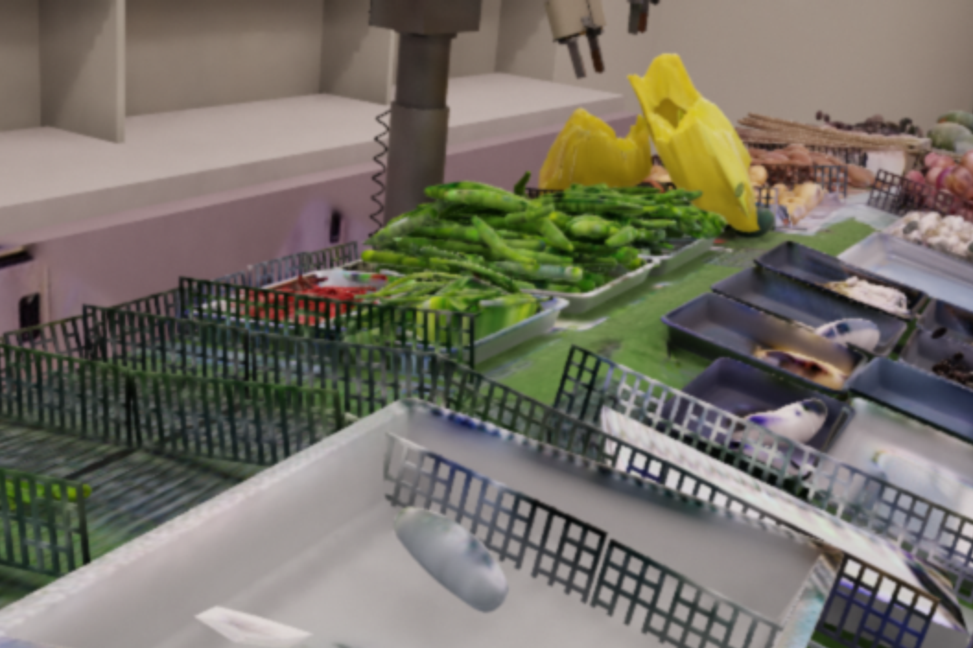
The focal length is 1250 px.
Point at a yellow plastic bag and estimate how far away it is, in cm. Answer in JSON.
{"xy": [717, 162], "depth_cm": 293.8}
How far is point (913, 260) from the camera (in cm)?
304.0
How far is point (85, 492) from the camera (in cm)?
148.6
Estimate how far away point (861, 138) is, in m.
4.102
